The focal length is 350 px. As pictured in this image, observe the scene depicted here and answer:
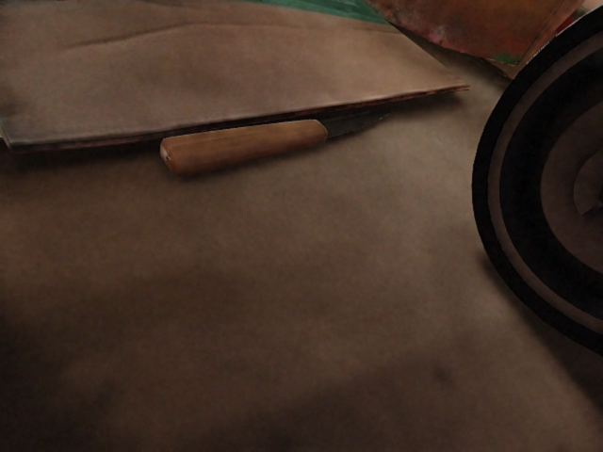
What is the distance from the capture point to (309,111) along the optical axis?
0.27 metres

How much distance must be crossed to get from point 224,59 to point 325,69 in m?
0.09

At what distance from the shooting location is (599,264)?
17.5cm

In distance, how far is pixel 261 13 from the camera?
0.31 m

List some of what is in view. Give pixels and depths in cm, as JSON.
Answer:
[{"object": "knife", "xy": [210, 154], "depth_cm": 20.0}]

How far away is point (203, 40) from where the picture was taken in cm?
26.2

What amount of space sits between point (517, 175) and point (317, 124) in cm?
13.6

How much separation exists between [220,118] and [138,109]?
4.7 cm

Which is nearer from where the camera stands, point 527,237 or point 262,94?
point 527,237

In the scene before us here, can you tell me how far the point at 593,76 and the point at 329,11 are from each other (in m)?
0.27

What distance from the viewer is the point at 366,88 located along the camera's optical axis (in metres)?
0.32

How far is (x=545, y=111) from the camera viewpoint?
0.20 meters

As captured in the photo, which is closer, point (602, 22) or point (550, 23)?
point (602, 22)

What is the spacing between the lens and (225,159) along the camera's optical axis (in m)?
0.21

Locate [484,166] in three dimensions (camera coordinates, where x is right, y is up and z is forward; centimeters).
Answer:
(11.3, 3.7, 21.7)

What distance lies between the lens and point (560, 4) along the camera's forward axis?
1.317ft

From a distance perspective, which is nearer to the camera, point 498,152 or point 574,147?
point 574,147

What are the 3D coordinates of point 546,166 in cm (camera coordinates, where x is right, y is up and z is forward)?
(13.2, 3.2, 18.9)
